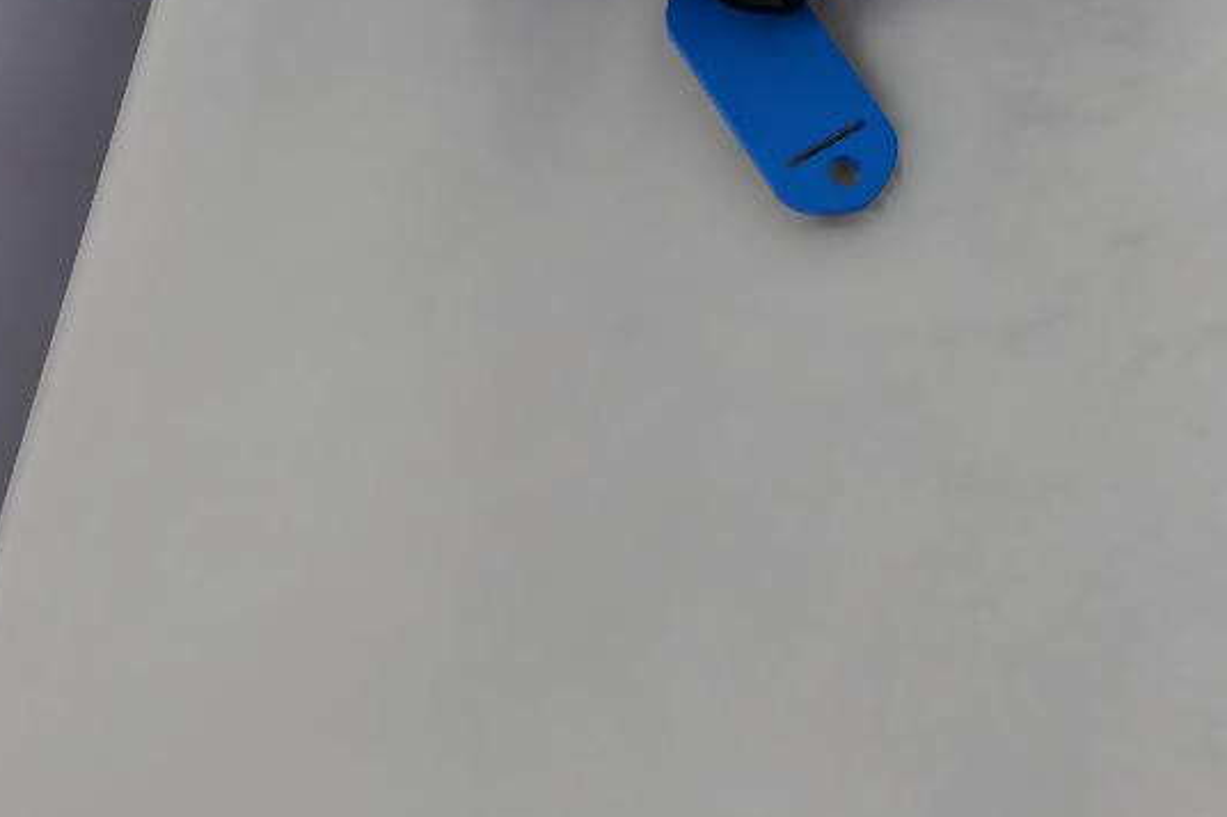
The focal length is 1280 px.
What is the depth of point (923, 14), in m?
0.219
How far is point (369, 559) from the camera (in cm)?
23.9
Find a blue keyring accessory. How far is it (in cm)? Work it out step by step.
Position in the image: (738, 67)
Edges: (728, 125), (837, 50)
Span in the image = sqrt((837 - 728)**2 + (125 - 50)**2) = 132 px
Real span ~ 2.3 cm
Depth = focal length * real span / span in the image = 1280 * 2.3 / 132 = 22.3 cm
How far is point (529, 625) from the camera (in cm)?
21.5
